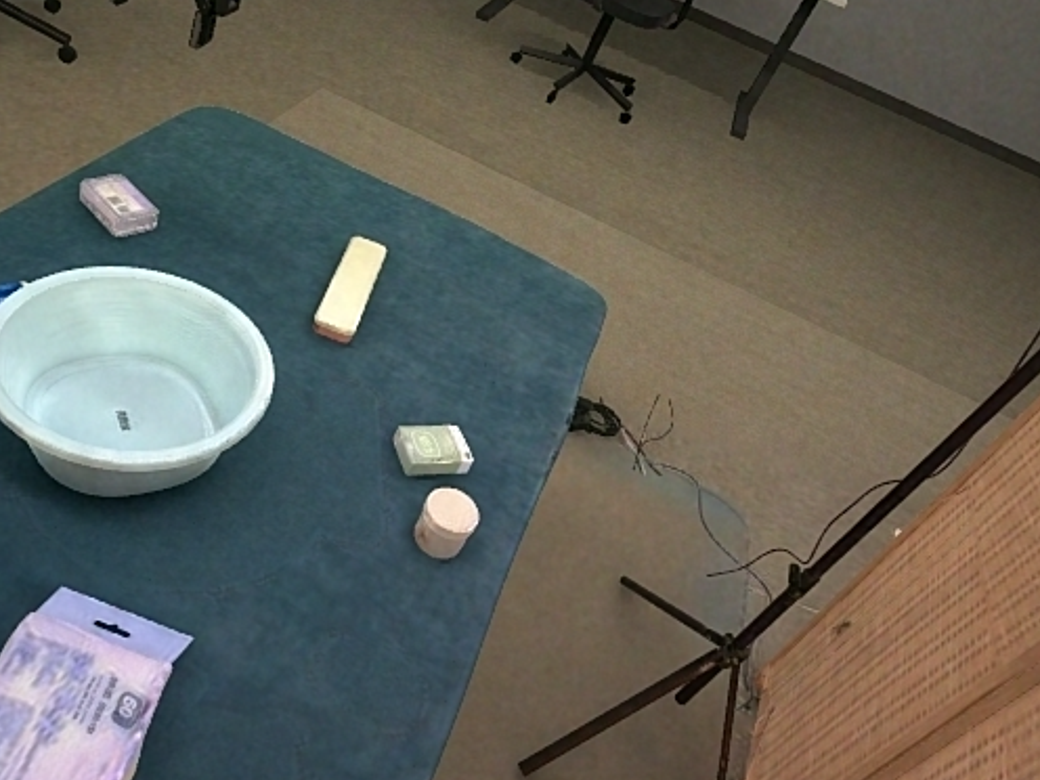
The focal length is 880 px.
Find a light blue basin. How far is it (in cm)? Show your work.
Location: (76, 372)
Endpoints: (44, 278), (209, 465)
Apparent span = √((209 − 44)² + (465 − 278)²) = 249 px
True span ≈ 23.9 cm
Depth = focal length × true span ÷ apparent span = 880 × 23.9 ÷ 249 = 84.5 cm
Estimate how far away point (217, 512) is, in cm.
81.0
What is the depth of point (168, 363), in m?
0.922
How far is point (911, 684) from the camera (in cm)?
129.2
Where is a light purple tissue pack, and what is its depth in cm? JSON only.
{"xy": [55, 766], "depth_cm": 54.7}
